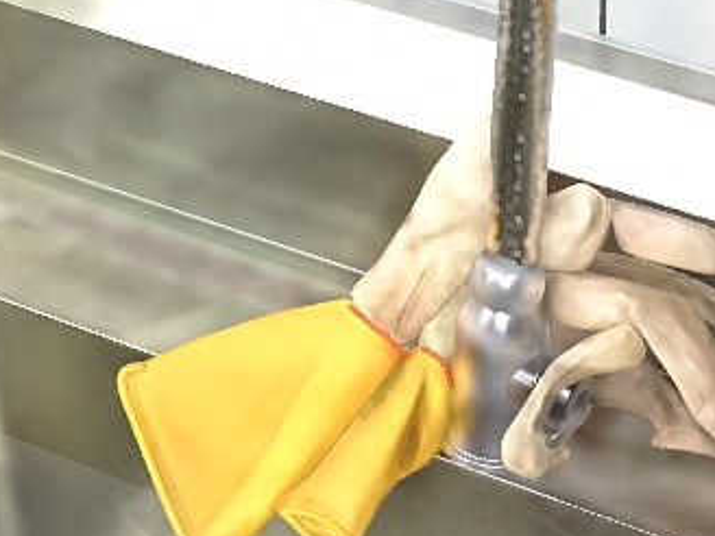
The Euclidean distance from the spot at pixel (225, 299) to the rubber gloves seen at (256, 386) measures 9 cm.
A string stretched from the spot at pixel (223, 336) to the spot at pixel (299, 447) would measure 7 cm.
The depth of the rubber gloves seen at (256, 386) is 105 cm.
Relative to the camera, the spot at pixel (105, 3) sits at a depth of 114 cm.
The picture puts the spot at pixel (469, 380) at a depth of 101 cm.
The vector from the spot at pixel (430, 412) to the spot at pixel (681, 155) has a length of 15 cm.
The picture puts the spot at pixel (430, 412) at a depth of 103 cm.
In camera coordinates, the spot at pixel (225, 299) has a depth of 113 cm.
